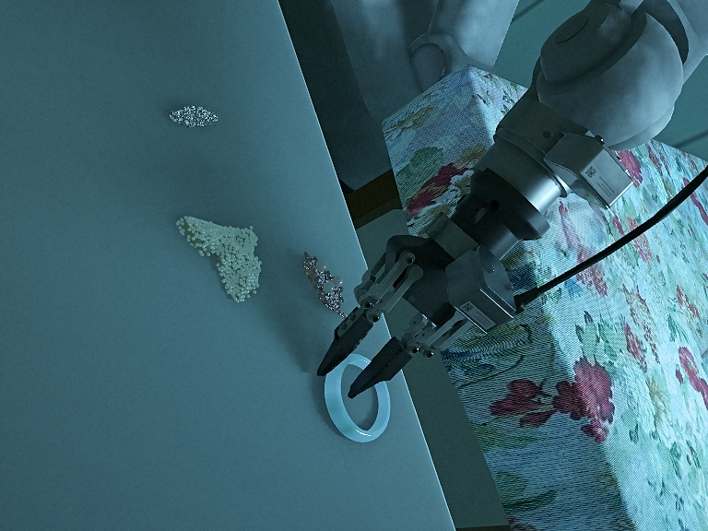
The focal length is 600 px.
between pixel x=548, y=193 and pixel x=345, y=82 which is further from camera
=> pixel x=345, y=82
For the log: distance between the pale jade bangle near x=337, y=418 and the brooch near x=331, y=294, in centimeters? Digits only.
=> 10.4
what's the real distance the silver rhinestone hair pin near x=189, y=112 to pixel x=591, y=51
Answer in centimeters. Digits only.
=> 29.2
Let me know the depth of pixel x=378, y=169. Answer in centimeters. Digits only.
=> 122.6
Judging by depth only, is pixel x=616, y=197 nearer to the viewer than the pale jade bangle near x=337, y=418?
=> Yes.
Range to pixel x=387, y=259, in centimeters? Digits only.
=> 44.4
